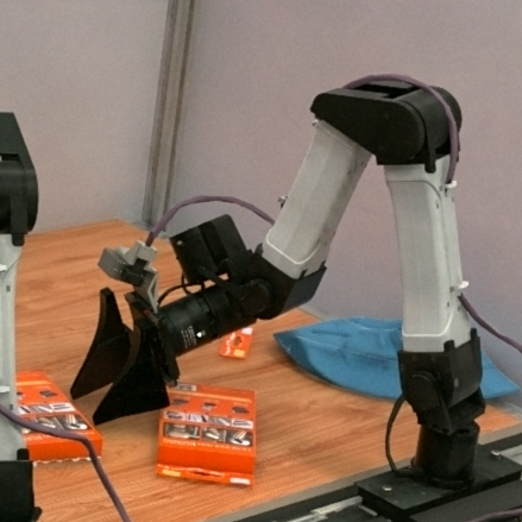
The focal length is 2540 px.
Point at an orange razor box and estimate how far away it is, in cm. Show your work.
Location: (227, 419)
Opposite edges: (159, 428), (255, 437)
Span in pixels = √((255 - 159)² + (437 - 428)²) = 96 px
True span ≈ 10.1 cm
Depth = focal length · true span / span in pixels = 2540 · 10.1 / 96 = 267.2 cm
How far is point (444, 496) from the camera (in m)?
2.616
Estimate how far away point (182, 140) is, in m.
3.283
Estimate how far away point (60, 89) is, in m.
3.131
